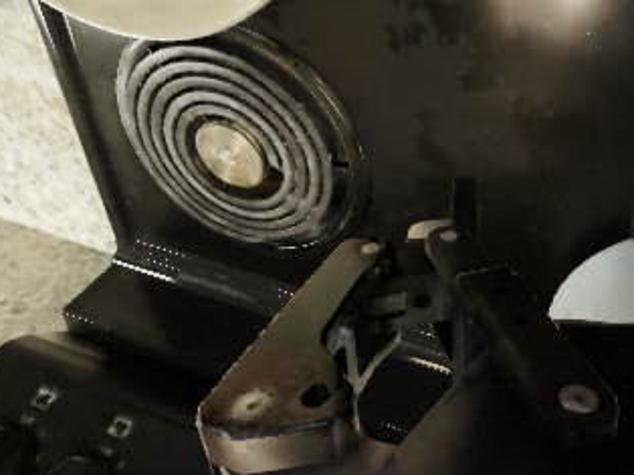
The point at <340, 283> lies at roughly 11 cm from the camera.
Between the point at <47, 227> and the point at <606, 237>, the more distant from the lens is the point at <47, 227>.
Relative to the camera, the point at <320, 148> sits at a depth of 39 cm.
From the viewpoint of this photo, the point at <420, 215> is 41 cm away.
From the lens, the point at <596, 186> is about 32 cm away.
The distance between the lens and the point at <3, 213> is 83 cm.
